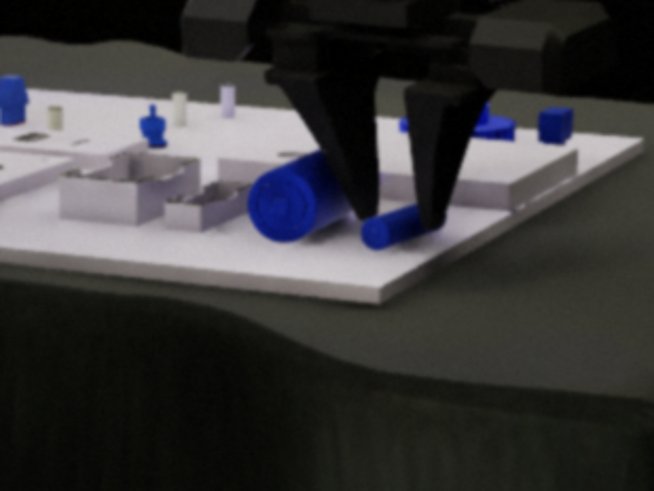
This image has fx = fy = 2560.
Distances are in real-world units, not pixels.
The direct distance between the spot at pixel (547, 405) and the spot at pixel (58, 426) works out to 0.23 m.
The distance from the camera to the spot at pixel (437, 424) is 0.92 m.
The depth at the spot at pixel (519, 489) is 0.92 m.
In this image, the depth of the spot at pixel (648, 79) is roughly 2.03 m.
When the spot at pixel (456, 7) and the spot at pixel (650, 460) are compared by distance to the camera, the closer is the spot at pixel (650, 460).
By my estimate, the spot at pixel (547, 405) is 0.91 m from the camera.
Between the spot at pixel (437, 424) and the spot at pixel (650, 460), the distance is 0.08 m.
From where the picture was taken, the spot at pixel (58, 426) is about 1.04 m away.
